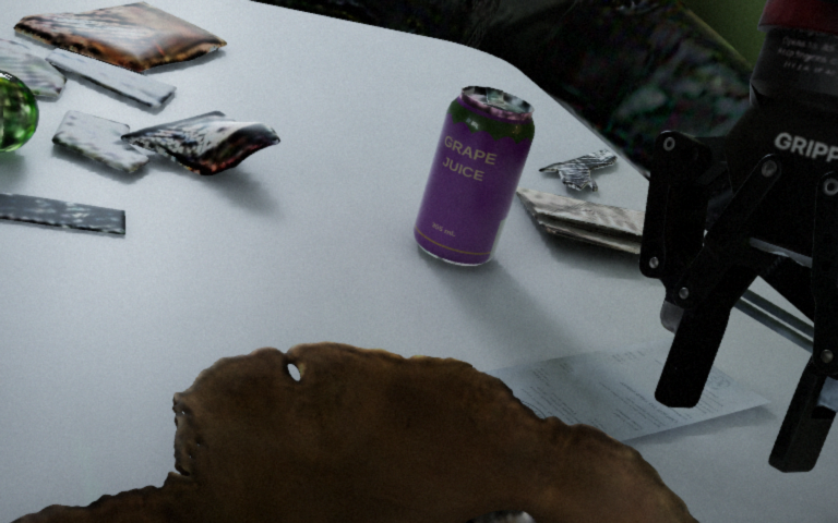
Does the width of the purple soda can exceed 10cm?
no
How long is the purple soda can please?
13.1cm
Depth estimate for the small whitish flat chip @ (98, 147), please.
73.6cm
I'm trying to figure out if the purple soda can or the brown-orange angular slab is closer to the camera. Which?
the purple soda can
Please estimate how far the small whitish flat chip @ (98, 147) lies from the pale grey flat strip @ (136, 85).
17.5cm
